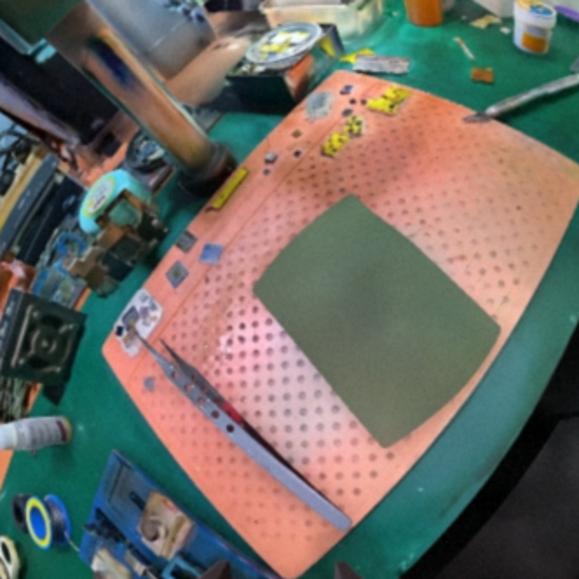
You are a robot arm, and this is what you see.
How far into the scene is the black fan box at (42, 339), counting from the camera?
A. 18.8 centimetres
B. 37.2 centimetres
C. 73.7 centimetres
A
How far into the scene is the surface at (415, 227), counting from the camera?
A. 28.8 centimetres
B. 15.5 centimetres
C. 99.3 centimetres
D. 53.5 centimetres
B
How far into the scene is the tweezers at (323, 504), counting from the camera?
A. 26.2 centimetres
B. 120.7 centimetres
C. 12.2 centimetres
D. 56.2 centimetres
C
